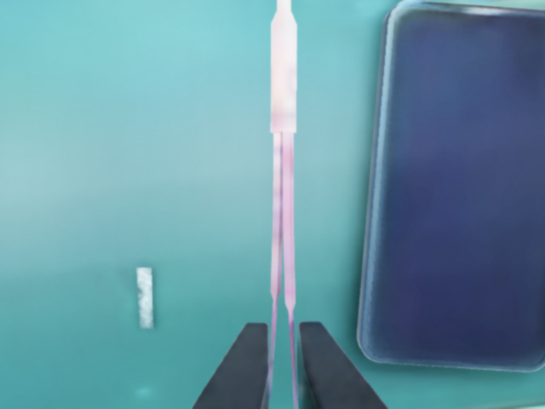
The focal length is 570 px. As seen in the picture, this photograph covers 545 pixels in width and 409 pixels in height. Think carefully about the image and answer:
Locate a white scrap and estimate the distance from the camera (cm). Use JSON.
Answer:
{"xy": [145, 303], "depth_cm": 25.0}

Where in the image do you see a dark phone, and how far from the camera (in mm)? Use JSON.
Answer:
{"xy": [496, 81], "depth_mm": 238}

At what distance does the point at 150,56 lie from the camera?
24.4 centimetres

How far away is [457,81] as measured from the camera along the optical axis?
0.24 metres

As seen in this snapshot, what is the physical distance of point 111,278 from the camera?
0.25 metres

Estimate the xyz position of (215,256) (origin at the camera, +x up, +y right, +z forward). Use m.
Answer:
(-0.023, -0.025, 0.251)

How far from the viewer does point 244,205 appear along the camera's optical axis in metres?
0.25

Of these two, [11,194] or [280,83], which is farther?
[11,194]

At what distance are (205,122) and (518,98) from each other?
0.435ft

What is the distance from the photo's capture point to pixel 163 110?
0.25 meters

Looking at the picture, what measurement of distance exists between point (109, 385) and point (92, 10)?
0.17 meters

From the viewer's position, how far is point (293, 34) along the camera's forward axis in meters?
0.10

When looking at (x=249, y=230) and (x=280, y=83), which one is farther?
(x=249, y=230)

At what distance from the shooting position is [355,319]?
255 millimetres

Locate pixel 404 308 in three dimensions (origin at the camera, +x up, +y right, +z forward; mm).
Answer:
(-44, 57, 243)

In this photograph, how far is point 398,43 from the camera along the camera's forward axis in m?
0.23

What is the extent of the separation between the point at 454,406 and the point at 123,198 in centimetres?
17.7

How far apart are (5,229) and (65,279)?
0.03 m
